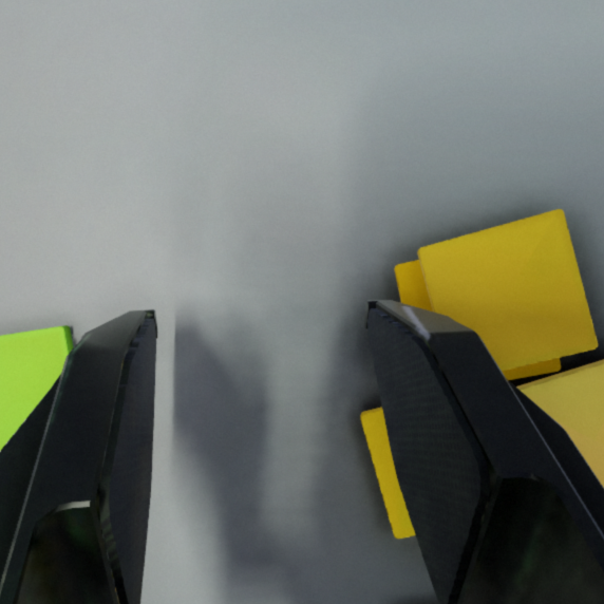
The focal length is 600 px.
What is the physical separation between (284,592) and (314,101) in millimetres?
105

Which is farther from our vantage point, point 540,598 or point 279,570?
point 279,570

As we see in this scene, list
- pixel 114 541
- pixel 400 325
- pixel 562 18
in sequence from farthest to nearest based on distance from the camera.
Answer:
pixel 562 18, pixel 400 325, pixel 114 541

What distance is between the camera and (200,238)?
5.02 inches

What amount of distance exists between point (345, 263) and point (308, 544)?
6.1 centimetres

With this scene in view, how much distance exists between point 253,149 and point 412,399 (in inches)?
2.58

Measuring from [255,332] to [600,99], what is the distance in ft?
0.264

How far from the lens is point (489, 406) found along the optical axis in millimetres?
71

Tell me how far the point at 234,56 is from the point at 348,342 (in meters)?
0.064

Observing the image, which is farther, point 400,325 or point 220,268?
point 220,268

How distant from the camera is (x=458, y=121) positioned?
122 mm

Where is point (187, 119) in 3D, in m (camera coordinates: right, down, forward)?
(-0.025, -0.038, 0.127)

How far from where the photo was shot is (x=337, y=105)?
124 millimetres

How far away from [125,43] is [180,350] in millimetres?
67

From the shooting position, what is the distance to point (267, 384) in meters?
0.127

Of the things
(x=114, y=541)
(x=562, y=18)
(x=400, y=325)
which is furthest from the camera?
(x=562, y=18)

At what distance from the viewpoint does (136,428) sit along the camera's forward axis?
80 millimetres

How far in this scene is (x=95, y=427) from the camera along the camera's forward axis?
0.065 metres

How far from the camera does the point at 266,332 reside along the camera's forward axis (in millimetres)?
127

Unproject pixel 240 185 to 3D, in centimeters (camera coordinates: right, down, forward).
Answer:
(-1.3, -2.4, 12.6)

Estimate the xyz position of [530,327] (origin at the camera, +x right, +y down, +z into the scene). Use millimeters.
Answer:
(42, 5, 114)

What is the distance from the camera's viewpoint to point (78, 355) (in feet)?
0.249

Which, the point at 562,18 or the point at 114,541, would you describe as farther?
the point at 562,18
